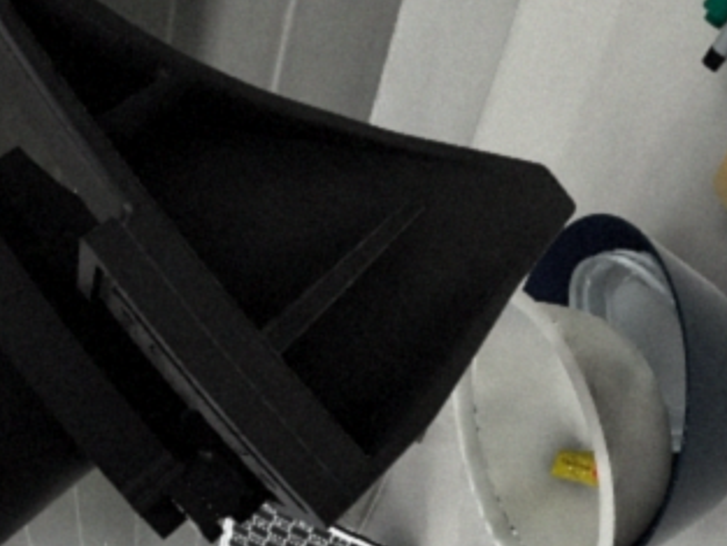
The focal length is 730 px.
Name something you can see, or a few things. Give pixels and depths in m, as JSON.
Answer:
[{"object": "white bowl", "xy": [516, 384], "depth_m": 0.378}]

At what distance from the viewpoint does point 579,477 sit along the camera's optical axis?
35.0cm

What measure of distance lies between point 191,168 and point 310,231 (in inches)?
0.85

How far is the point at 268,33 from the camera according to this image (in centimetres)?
64.3

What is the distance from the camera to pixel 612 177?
0.44m

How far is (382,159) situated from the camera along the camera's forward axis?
0.415 feet

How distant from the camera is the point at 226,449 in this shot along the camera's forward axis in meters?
0.12

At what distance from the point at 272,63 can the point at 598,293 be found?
433 millimetres

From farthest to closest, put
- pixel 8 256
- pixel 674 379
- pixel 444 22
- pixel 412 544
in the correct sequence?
pixel 412 544 > pixel 444 22 > pixel 674 379 > pixel 8 256

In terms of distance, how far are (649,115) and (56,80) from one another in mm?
384

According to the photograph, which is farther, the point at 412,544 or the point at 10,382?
the point at 412,544

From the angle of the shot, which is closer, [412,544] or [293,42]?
[293,42]

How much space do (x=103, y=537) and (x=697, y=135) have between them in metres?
1.20

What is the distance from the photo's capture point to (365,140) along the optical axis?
0.12m

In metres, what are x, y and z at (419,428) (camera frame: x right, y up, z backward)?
(0.008, -0.022, -0.100)

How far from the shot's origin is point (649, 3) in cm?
40.5

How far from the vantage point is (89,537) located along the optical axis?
47.35 inches

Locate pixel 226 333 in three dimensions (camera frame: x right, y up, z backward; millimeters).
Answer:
(-17, -8, -91)
